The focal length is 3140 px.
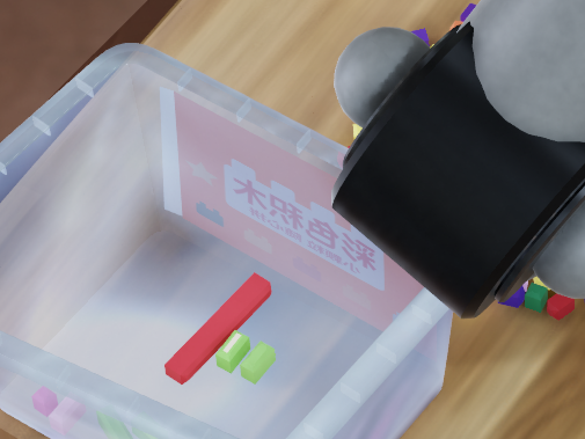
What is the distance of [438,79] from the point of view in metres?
1.001

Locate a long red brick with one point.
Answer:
[181, 364]

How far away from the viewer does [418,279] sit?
1.032 metres

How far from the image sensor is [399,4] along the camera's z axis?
62.00 inches

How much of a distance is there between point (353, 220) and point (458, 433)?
1.326ft

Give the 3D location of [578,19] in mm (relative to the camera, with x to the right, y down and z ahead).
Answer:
(89, -63, 984)

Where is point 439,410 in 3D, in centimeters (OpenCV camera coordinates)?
(6.7, 8.7, 142.9)

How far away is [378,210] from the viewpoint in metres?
1.016

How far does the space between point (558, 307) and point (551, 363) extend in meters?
0.027

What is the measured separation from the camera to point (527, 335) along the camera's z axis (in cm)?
145.0

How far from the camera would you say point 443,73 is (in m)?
1.002

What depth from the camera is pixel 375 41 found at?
1.034 meters

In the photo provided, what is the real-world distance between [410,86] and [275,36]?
1.864 feet

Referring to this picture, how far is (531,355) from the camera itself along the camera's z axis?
144.4 cm
